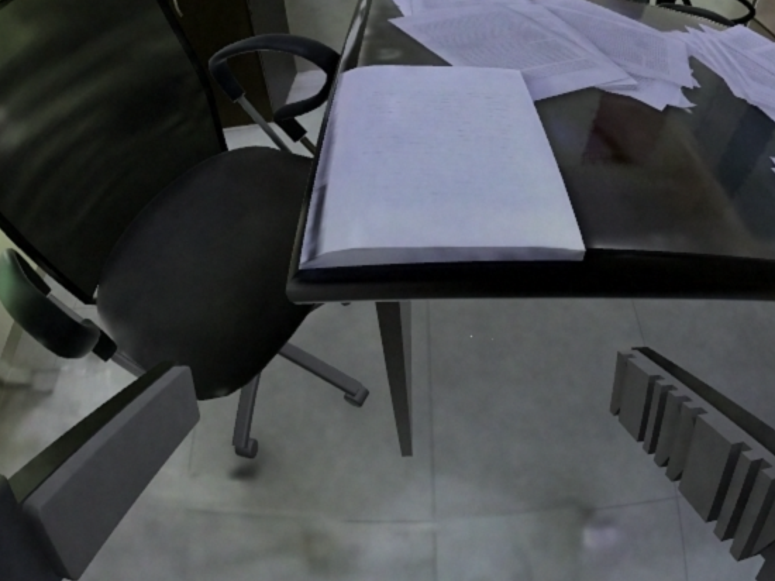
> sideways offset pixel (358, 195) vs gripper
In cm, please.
Probably 3.6 centimeters to the left.
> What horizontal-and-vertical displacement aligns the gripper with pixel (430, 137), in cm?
Move 2.5 centimeters to the right and 9.1 centimeters up to align with pixel (430, 137).
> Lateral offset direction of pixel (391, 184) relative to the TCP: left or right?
Pixel (391, 184)? left.
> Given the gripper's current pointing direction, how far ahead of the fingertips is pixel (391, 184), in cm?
30.8 centimeters forward.
